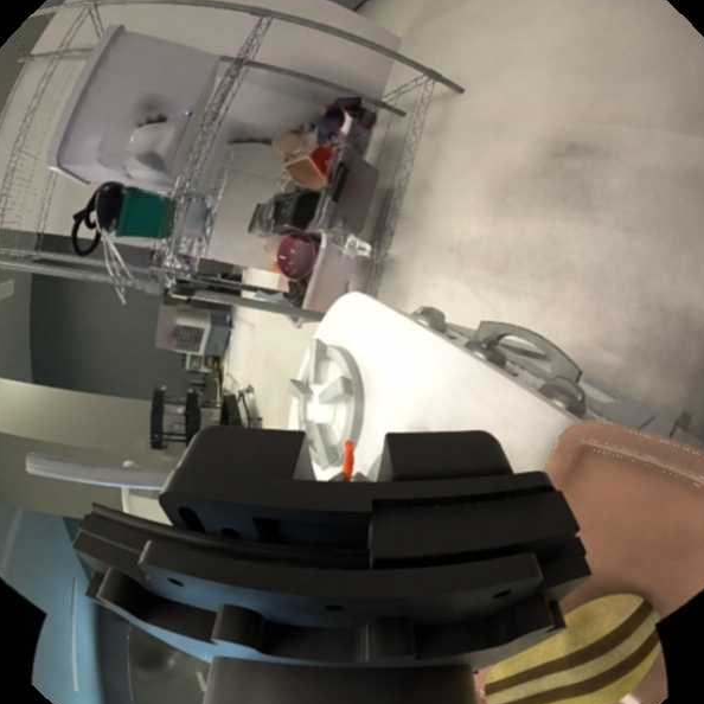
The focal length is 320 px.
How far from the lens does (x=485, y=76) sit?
70.3 cm

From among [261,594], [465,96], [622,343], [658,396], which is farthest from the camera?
[465,96]

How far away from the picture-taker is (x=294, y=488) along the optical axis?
3.9cm

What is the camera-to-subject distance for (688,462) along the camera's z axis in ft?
0.227

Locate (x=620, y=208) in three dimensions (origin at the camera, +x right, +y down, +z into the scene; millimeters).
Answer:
(510, -274, 417)

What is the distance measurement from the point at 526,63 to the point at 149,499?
2.298 m

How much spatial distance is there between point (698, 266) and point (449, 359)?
0.529 m

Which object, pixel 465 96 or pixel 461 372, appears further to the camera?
pixel 465 96

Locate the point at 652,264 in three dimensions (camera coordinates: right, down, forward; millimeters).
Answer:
(521, -150, 370)

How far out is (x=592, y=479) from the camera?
0.371 feet

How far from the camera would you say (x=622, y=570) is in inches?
3.35

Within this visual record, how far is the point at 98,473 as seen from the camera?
0.267 metres

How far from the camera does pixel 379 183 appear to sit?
1176 mm

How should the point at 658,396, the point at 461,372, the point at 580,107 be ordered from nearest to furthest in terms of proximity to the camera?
1. the point at 461,372
2. the point at 658,396
3. the point at 580,107

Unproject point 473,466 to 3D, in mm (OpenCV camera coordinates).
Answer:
(18, 17, 44)

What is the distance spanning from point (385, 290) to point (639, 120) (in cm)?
90.2

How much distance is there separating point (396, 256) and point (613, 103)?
0.807 metres

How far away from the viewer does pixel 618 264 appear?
0.431 metres

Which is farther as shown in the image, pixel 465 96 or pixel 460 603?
pixel 465 96

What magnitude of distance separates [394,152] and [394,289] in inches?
23.90

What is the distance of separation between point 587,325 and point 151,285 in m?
0.968

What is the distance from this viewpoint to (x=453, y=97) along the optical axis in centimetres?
83.1

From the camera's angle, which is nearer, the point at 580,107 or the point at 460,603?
the point at 460,603
